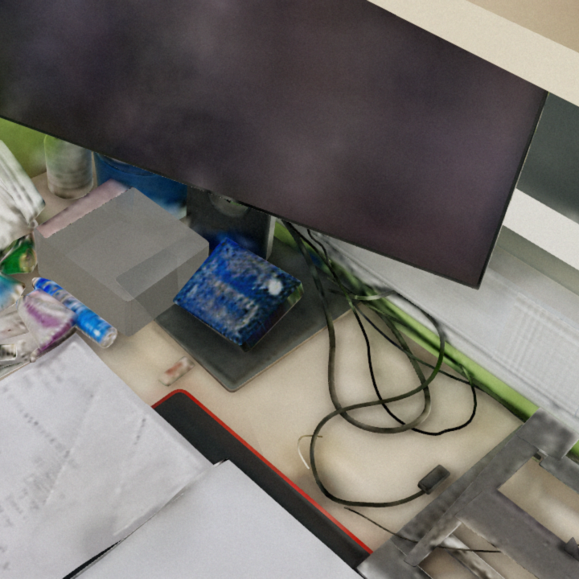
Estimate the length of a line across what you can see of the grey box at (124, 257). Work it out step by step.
Real size ~ 15.7 cm
Edges: (60, 212), (176, 294)
Size in the image = sqrt((176 - 60)**2 + (294 - 212)**2) = 142 px
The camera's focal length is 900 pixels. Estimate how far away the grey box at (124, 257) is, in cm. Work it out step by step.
Depth = focal length * real size / size in the image = 900 * 15.7 / 142 = 99.5 cm
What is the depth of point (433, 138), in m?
0.719
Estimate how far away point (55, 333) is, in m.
0.920
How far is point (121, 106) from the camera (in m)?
0.869
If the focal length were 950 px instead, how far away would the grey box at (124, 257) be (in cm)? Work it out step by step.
Depth = focal length * real size / size in the image = 950 * 15.7 / 142 = 105.0 cm
